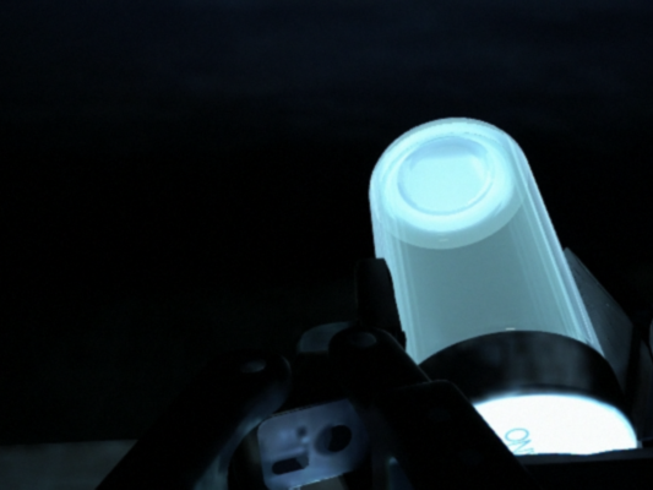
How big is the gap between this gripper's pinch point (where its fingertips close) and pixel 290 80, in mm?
169

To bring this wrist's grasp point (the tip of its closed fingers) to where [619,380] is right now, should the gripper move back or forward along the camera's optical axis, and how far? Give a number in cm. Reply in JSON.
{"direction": "back", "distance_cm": 3.3}

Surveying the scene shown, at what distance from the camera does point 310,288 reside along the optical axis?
388 mm

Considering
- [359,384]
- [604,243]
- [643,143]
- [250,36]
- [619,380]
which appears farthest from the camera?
[604,243]

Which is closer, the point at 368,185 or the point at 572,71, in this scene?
the point at 572,71

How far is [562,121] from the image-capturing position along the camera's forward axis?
33.1 cm

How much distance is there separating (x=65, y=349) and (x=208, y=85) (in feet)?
0.493

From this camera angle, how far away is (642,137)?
1.110ft

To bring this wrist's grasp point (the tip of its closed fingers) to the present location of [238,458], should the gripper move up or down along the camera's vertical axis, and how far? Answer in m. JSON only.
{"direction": "down", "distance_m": 0.024}

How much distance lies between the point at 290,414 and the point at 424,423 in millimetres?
29

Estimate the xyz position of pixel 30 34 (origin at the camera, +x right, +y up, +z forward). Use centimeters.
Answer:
(-11.7, 8.3, 29.4)

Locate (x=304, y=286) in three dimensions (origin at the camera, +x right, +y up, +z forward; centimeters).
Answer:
(-1.2, -2.2, 39.0)

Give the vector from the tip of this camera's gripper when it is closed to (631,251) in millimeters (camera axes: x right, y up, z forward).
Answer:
(125, 7, 214)

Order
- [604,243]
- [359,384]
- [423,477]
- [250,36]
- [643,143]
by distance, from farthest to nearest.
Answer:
[604,243], [643,143], [250,36], [359,384], [423,477]

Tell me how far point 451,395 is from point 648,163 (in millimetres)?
289

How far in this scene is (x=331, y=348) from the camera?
0.122 meters

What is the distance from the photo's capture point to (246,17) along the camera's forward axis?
293mm

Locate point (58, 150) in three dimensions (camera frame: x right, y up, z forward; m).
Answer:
(-0.119, 0.042, 0.330)

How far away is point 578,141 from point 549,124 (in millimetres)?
18

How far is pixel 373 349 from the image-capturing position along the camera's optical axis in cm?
12.0

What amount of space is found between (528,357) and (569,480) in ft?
0.119

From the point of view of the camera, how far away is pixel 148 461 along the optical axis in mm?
96

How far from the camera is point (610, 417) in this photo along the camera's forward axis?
126mm

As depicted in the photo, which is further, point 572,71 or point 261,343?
point 261,343

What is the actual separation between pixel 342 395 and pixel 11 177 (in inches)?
10.59

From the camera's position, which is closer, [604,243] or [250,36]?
[250,36]

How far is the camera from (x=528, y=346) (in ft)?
0.421
